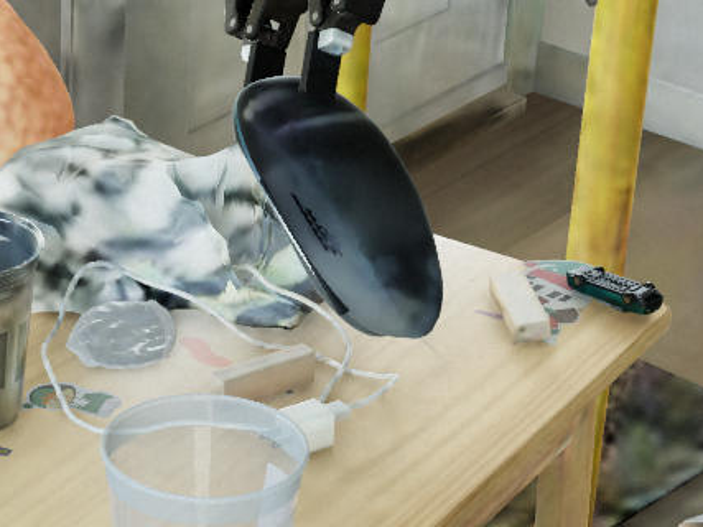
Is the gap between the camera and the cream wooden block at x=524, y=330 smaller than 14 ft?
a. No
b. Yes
b. Yes
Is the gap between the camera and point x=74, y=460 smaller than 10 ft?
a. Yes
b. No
a. Yes
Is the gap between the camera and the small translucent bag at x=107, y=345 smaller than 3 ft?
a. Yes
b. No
b. No
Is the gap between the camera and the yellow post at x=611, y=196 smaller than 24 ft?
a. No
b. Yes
b. Yes
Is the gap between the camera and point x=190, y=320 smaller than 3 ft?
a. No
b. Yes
a. No
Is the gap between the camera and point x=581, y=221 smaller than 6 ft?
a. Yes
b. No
b. No
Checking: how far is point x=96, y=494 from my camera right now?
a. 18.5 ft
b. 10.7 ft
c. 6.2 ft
c. 6.2 ft
